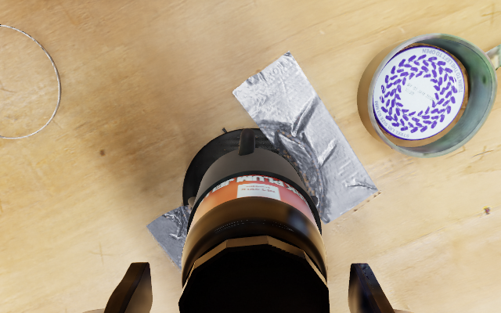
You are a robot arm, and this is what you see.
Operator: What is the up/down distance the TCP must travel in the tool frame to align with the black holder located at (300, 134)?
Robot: 36 mm up.
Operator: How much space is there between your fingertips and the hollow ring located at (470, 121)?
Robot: 184 mm.
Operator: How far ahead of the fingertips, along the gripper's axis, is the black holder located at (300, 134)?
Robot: 109 mm.
